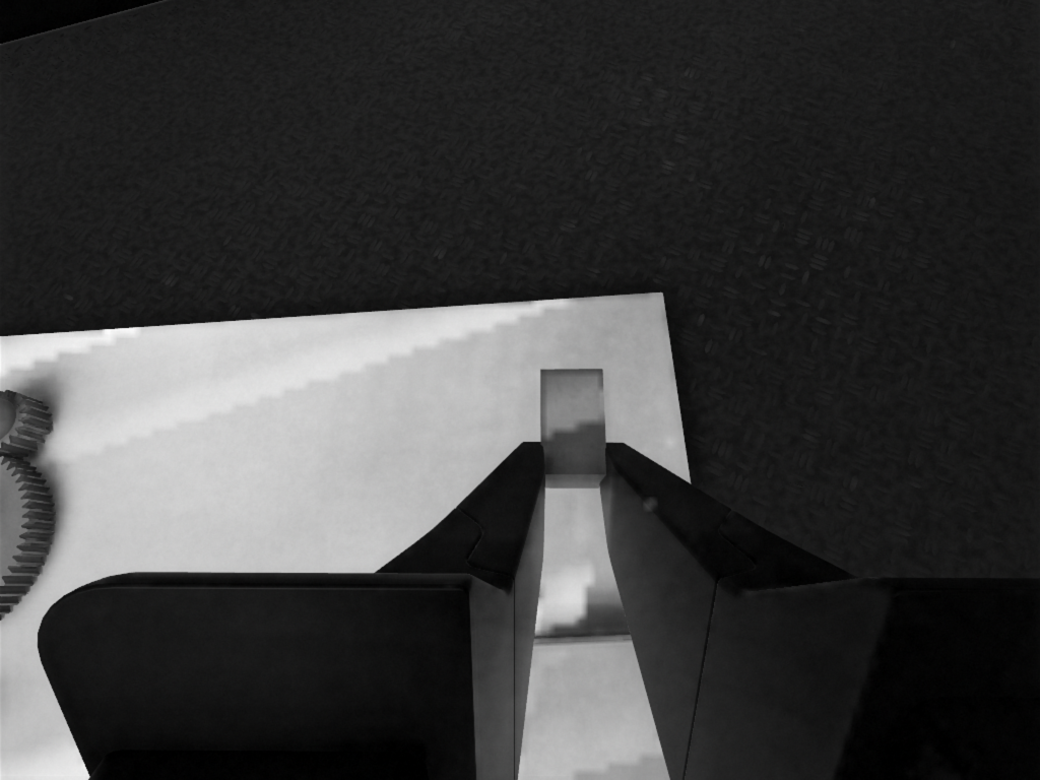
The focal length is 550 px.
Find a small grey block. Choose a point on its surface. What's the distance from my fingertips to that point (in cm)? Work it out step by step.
Where the fingertips would meet: pixel (565, 467), depth ≈ 11.0 cm
Small grey block: pixel (575, 405), depth ≈ 10.6 cm
Forward = object depth - fingertip depth = 10.6 - 11.0 = -0.4 cm
Right of the fingertips ≈ 0.2 cm
Down from the fingertips ≈ -1.2 cm
Distance = √(forward² + right² + down²) = √((-0.4)² + 0.2² + (-1.2)²) = 1.3 cm
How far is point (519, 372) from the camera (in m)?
0.19
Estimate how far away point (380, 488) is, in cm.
18.0
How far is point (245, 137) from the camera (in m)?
0.24
